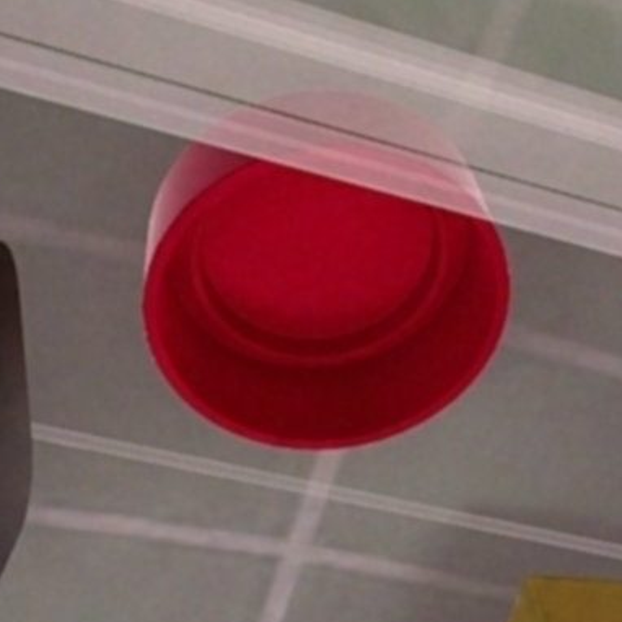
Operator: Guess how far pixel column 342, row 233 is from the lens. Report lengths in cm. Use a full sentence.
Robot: Measured from the camera, pixel column 342, row 233 is 9 cm away.
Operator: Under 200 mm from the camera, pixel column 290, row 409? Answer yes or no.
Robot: yes
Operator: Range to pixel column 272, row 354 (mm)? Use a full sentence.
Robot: From the viewpoint of this photo, pixel column 272, row 354 is 97 mm away.
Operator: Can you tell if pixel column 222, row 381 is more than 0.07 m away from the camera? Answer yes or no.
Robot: yes
